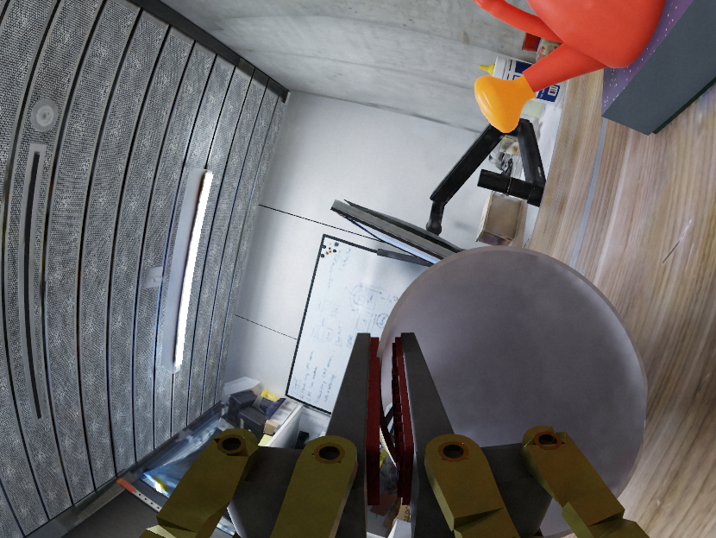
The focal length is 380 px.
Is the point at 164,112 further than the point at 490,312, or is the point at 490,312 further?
the point at 164,112

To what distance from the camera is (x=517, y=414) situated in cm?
22.1

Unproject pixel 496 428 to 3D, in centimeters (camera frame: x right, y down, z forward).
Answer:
(10.5, 12.5, 25.9)

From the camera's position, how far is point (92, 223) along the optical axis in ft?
4.516

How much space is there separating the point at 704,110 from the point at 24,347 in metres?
1.950

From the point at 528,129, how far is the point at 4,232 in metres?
1.723

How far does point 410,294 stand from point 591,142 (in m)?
0.421

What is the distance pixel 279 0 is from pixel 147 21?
645 millimetres

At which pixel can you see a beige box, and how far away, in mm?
(506,223), 1077 mm

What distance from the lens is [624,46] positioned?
6.54 inches

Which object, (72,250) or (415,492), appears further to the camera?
(72,250)

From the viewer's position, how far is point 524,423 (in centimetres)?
20.7

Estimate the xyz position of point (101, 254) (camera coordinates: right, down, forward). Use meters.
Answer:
(-1.203, -0.049, 1.478)

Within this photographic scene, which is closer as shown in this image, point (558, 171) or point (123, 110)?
point (558, 171)

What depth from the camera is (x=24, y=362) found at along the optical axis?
1.129m

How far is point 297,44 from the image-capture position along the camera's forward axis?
1.563 metres

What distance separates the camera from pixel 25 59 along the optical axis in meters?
0.778

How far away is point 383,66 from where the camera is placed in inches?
62.84
